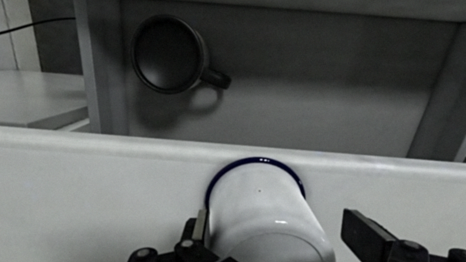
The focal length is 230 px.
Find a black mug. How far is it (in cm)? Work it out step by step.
Location: (182, 62)
Opposite edges: (144, 85), (204, 41)
Apparent span = sqrt((204 - 144)^2 + (85 - 41)^2) = 74 px
Physical span ≈ 9.1 cm
Distance = focal length * physical span / apparent span = 230 * 9.1 / 74 = 28.3 cm
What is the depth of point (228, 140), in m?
0.398
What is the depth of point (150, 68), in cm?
28.2
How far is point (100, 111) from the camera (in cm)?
32.8
